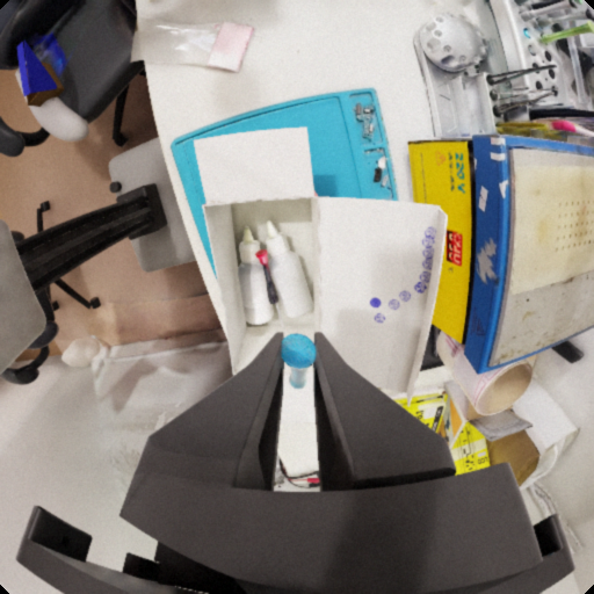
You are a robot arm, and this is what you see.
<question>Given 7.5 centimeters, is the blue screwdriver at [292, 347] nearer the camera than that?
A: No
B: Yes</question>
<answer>A</answer>
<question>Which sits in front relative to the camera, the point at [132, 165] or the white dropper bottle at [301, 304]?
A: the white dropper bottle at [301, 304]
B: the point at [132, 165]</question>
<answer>A</answer>
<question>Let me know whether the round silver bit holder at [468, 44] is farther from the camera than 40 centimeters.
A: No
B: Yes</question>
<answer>A</answer>
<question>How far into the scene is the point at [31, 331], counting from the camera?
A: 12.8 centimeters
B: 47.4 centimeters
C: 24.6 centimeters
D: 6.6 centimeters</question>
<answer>C</answer>
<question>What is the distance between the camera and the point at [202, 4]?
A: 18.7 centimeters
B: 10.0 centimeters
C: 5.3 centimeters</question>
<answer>A</answer>
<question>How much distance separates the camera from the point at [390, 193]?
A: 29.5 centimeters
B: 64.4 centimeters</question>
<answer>A</answer>
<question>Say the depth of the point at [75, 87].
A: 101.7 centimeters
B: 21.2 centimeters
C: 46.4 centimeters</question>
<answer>C</answer>
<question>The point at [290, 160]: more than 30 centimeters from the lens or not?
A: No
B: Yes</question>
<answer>A</answer>
